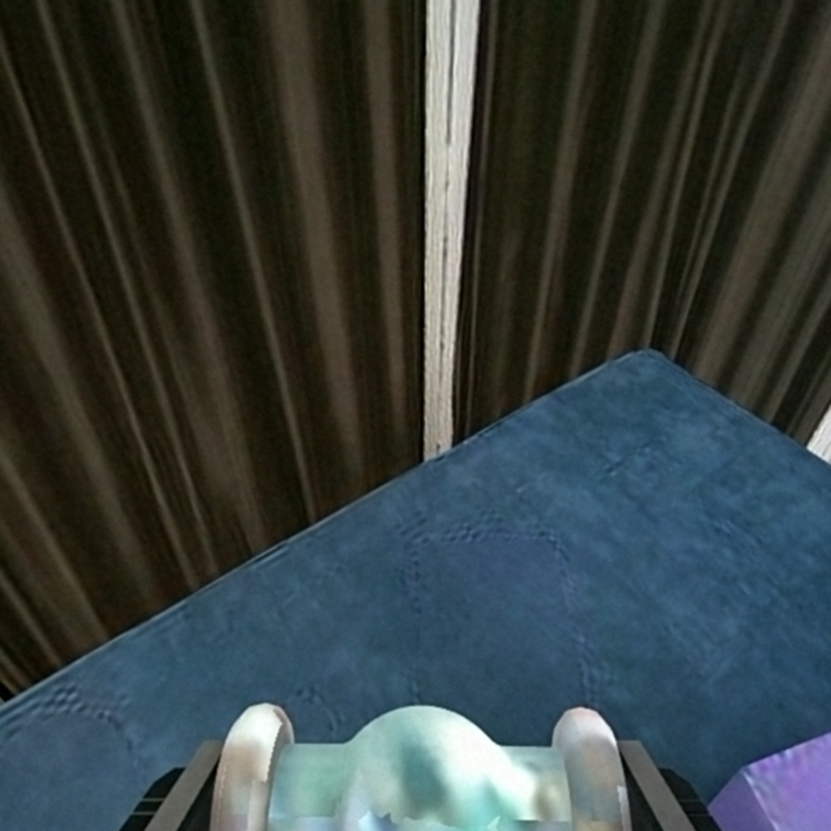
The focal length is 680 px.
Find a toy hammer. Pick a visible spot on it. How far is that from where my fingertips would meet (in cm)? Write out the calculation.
Where the fingertips would meet: at (422, 781), depth ≈ 14.2 cm
Toy hammer: at (341, 819), depth ≈ 11.9 cm
Ahead = object depth - fingertip depth = 11.9 - 14.2 = -2.3 cm
Right of the fingertips ≈ -1.4 cm
Down from the fingertips ≈ -0.7 cm
Distance = √(ahead² + right² + down²) = √((-2.3)² + (-1.4)² + (-0.7)²) = 2.8 cm
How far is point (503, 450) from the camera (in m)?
0.48
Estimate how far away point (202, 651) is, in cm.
36.7
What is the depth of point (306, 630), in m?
0.38
